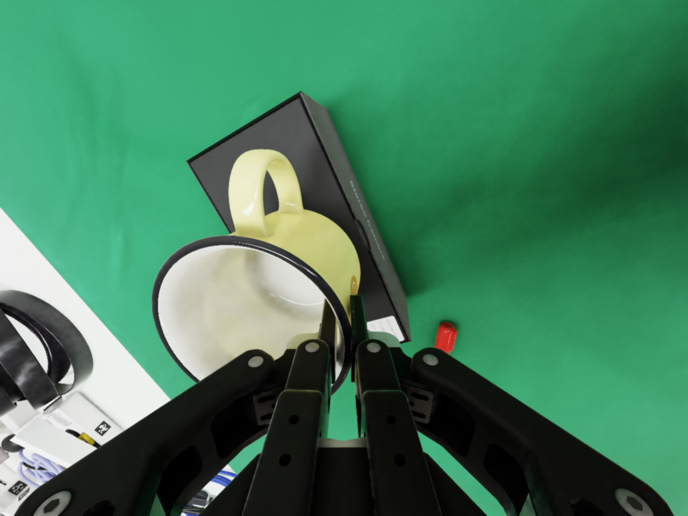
**How much farther from the camera is the black strap coil near (20, 366) than the surface at (253, 424)?**
Approximately 11.3 inches.

**I'm wondering how far the black strap coil near (20, 366) is from the marker near (446, 331).**
It comes to 23.1 inches.

**does the marker near (446, 331) sit further than 6 inches away from the lens
Reply YES or NO.**
YES.

**The surface at (19, 335) — depth?**
About 15.1 inches from the camera.

**Please report the distance between the lens and the surface at (413, 278).**
Depth: 11.0 inches.

**what's the gap in depth from the surface at (276, 365) to the surface at (395, 63)**
Approximately 4.7 inches.

**What depth would a depth sensor at the camera report for the surface at (340, 80)?**
Close to 8.8 inches.

